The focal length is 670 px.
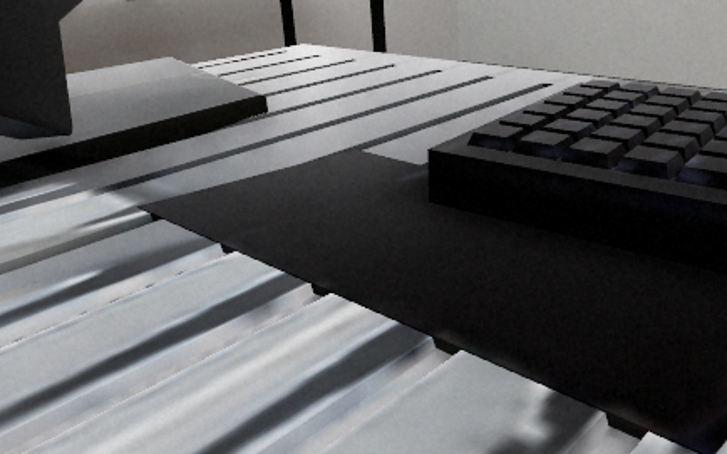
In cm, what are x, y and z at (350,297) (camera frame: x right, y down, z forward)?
(-0.3, 1.7, 16.5)

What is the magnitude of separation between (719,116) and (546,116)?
0.185 ft

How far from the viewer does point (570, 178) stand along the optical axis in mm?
179

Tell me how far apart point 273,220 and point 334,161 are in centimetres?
5.8

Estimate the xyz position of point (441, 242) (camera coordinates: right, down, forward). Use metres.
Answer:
(0.022, 0.004, 0.189)

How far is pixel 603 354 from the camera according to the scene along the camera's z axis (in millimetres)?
135

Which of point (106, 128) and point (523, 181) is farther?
point (106, 128)

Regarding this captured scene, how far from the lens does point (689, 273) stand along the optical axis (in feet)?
0.529

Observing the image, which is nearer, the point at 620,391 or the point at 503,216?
the point at 620,391

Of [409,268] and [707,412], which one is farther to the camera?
[409,268]

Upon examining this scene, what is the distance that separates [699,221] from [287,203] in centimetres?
12.7

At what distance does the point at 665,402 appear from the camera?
0.394 ft

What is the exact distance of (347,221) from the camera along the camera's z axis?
20.7 centimetres

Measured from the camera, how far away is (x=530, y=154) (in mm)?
197

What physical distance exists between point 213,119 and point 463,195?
163mm

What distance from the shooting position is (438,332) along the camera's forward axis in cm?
14.8

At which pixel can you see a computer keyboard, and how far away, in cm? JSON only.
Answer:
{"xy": [623, 178], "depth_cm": 17.4}

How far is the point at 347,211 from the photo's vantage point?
0.705 feet
